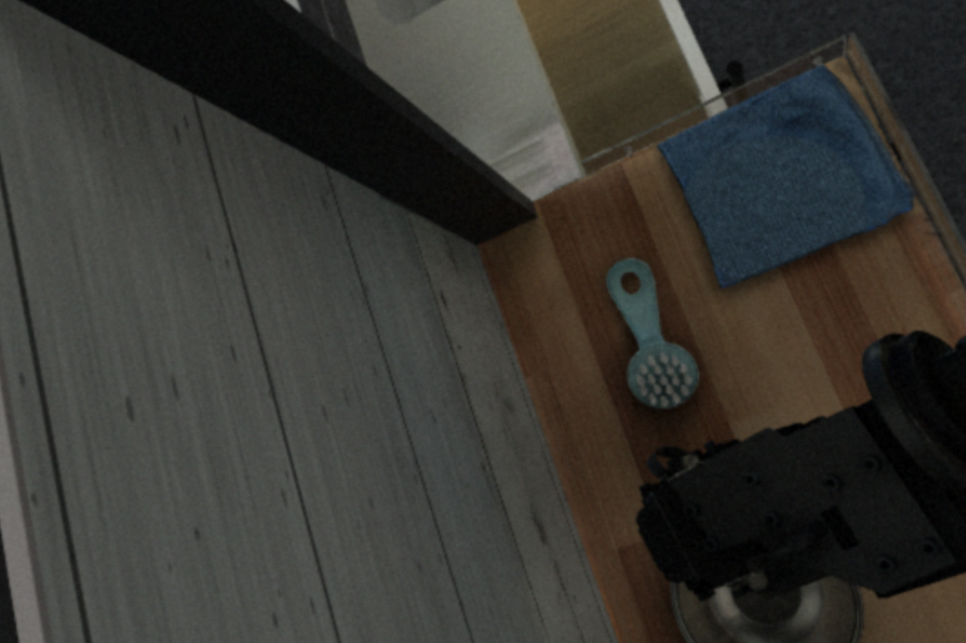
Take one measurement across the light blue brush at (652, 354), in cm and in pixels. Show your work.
Real span ≈ 9.7 cm
Edge pixels: (610, 269), (677, 404)
Apparent span = √((677 − 610)² + (404 − 269)²) = 151 px
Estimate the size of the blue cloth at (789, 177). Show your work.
Real span ≈ 10.3 cm
Edge pixels: (753, 96), (821, 248)
Apparent span = √((821 − 753)² + (248 − 96)²) = 167 px
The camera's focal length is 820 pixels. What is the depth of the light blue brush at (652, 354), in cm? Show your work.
Depth = focal length × real span / apparent span = 820 × 9.7 / 151 = 52.7 cm
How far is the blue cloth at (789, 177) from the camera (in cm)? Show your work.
Depth = focal length × real span / apparent span = 820 × 10.3 / 167 = 50.6 cm
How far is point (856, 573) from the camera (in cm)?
22.3
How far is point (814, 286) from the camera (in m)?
0.48
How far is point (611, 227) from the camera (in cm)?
54.2
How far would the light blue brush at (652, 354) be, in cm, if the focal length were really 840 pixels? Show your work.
Depth = focal length × real span / apparent span = 840 × 9.7 / 151 = 54.0 cm
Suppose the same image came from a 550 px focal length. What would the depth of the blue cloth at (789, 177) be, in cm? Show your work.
Depth = focal length × real span / apparent span = 550 × 10.3 / 167 = 33.9 cm
